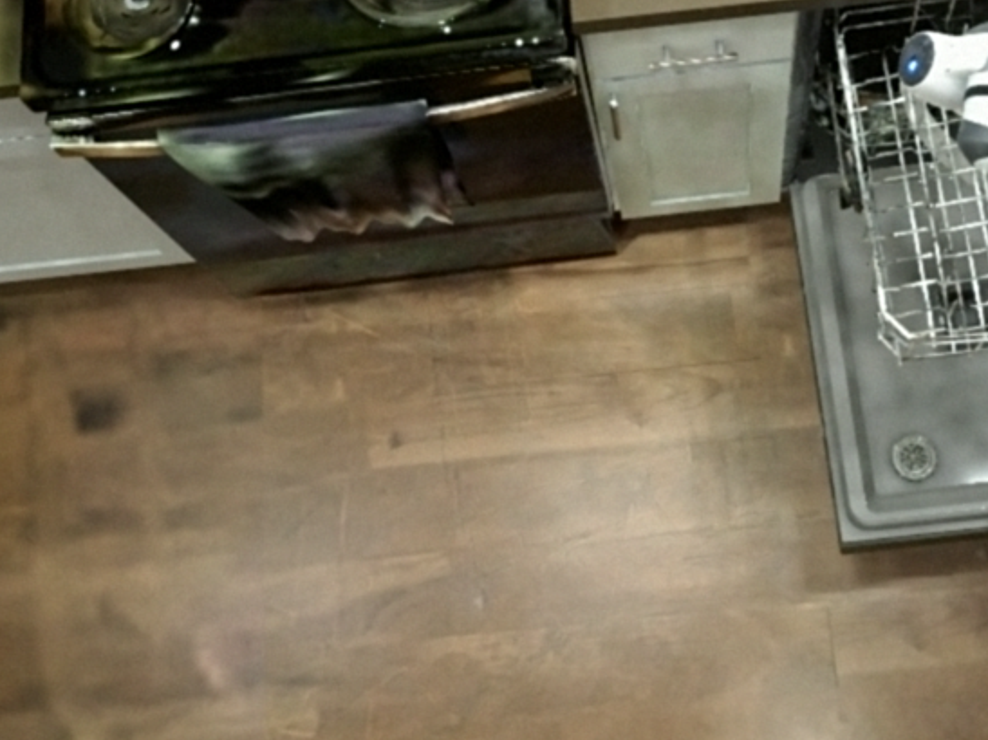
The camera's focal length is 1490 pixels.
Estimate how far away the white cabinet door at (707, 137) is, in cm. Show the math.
True size ~ 29.2 cm
Edges: (608, 148), (785, 130)
Size in the image = sqrt((785 - 608)**2 + (148 - 130)**2) = 178 px
Distance = focal length * true size / size in the image = 1490 * 29.2 / 178 = 244.4 cm
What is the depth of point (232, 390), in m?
2.84
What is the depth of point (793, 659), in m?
2.62
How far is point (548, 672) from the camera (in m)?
2.64
